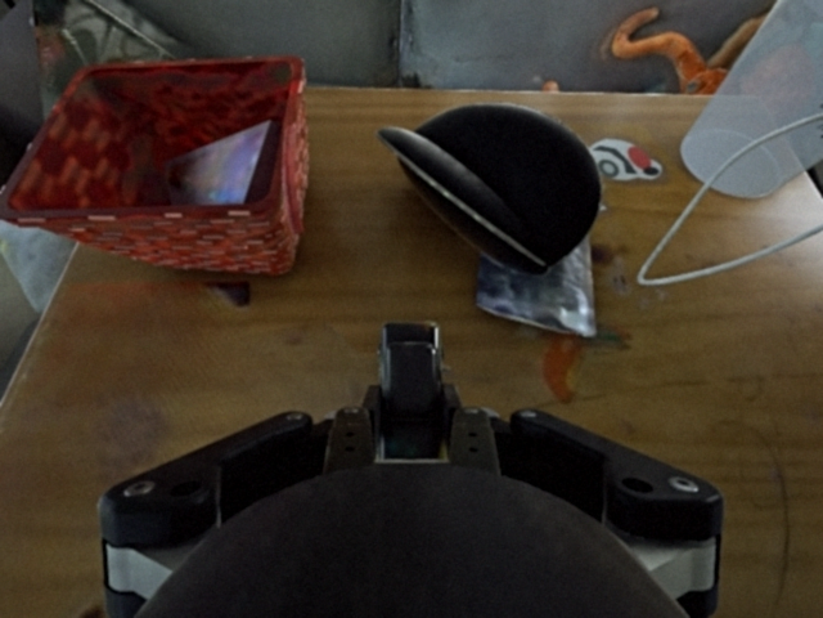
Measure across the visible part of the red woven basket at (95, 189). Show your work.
True size ≈ 12.4 cm
Edge pixels: (149, 262), (161, 61)
Apparent size = √((161 - 149)² + (262 - 61)²) = 201 px
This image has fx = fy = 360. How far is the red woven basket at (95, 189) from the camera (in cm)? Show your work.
Distance from the camera = focal length · true size / apparent size = 360 · 12.4 / 201 = 22.2 cm
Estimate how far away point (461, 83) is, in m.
0.990
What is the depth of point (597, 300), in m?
0.265
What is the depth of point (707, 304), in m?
0.264
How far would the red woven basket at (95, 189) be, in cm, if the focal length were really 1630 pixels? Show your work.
Distance from the camera = focal length · true size / apparent size = 1630 · 12.4 / 201 = 100.6 cm
